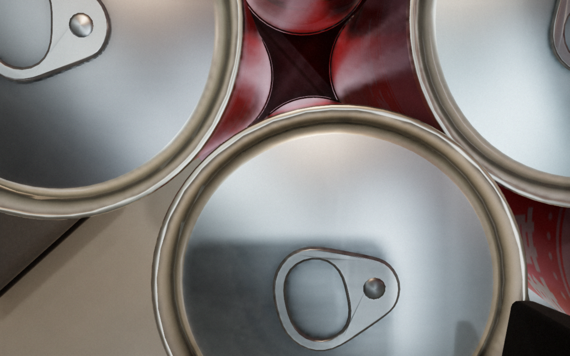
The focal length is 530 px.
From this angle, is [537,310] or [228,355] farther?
[228,355]

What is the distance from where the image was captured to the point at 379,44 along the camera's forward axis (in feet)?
0.486

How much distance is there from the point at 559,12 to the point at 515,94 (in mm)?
18

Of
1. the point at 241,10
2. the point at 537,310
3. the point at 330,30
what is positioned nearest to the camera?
the point at 537,310

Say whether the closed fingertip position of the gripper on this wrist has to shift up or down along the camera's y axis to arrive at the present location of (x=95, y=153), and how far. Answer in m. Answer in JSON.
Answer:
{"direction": "up", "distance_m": 0.030}

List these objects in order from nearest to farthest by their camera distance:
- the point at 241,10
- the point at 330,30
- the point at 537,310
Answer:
1. the point at 537,310
2. the point at 241,10
3. the point at 330,30

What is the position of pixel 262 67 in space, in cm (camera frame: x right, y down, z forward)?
(-0.9, -4.5, 21.3)

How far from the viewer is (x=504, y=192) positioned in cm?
19.9

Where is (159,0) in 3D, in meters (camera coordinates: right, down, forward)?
(-0.025, -0.035, 0.106)

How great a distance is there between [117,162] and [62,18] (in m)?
0.030

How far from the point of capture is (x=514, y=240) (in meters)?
0.111

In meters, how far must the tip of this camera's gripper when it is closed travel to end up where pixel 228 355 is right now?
0.038

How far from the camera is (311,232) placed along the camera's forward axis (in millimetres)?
112

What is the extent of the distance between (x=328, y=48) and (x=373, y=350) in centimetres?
23.5

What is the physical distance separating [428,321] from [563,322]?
49 millimetres

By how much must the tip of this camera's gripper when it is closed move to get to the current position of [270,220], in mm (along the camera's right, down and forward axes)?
(7, -16, 29)

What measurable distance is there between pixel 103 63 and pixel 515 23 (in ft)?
0.274

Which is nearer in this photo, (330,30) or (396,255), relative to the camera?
(396,255)

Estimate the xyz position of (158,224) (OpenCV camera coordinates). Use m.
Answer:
(-0.296, 0.109, 1.244)

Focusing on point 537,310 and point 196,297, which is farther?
point 196,297

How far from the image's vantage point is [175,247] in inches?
4.65

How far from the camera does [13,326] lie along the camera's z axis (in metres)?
1.293

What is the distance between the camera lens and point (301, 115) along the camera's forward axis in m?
0.107

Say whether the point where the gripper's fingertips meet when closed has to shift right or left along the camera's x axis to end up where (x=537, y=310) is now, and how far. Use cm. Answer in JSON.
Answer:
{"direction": "right", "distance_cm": 4.5}

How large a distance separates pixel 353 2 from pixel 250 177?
167 millimetres

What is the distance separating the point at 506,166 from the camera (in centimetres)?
11.6

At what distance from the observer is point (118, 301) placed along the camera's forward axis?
1.280 m
